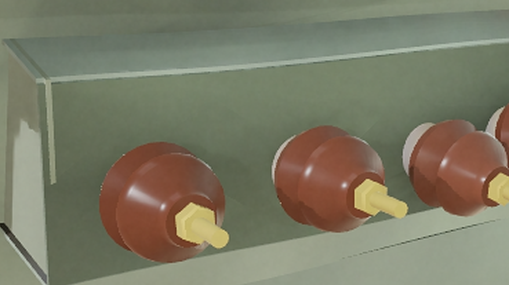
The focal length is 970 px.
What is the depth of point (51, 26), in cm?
58.8
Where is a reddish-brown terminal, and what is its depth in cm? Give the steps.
Position in the image: (168, 192)
Opposite edges: (99, 208), (224, 196)
Size in pixels = sqrt((224 - 99)**2 + (208 - 196)**2) = 126 px
Actual size ~ 7.0 cm
Distance from the camera = focal length * actual size / size in pixels = 970 * 7.0 / 126 = 53.9 cm
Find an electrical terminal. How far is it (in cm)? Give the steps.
Position in the image: (468, 175)
Opposite edges: (465, 121), (473, 216)
Size in pixels = sqrt((473 - 465)**2 + (216 - 121)**2) = 95 px
Actual size ~ 6.9 cm
Distance from the camera = focal length * actual size / size in pixels = 970 * 6.9 / 95 = 70.5 cm
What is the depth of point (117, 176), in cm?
54.4
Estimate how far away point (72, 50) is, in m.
0.58
